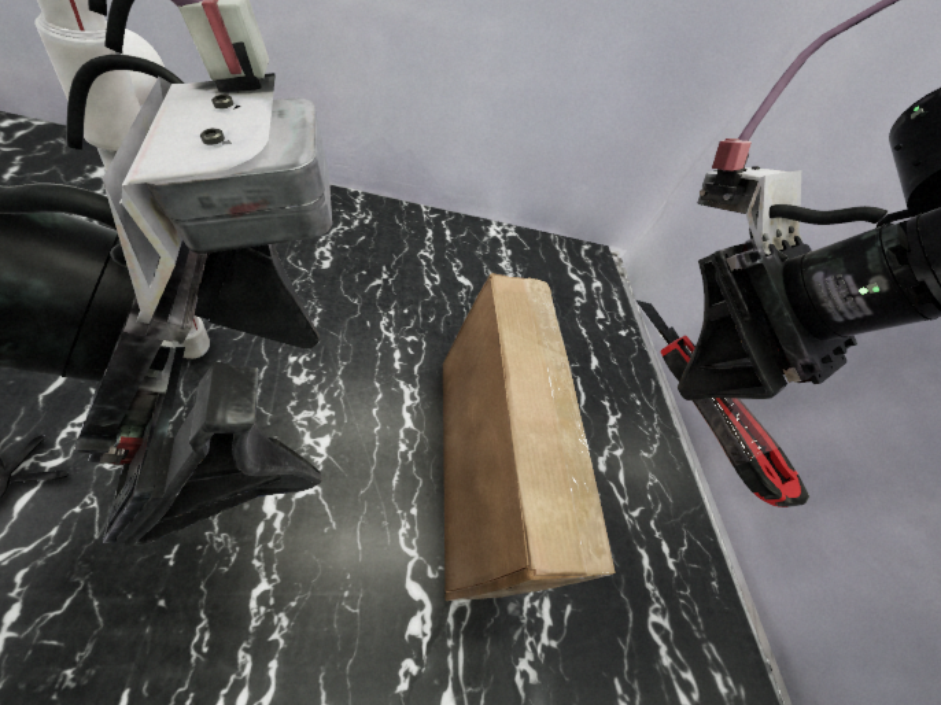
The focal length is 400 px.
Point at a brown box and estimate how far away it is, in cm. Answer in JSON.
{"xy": [515, 495], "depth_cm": 28.4}
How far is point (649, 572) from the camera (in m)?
0.46
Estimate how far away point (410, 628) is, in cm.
36.5
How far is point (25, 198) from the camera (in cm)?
10.5
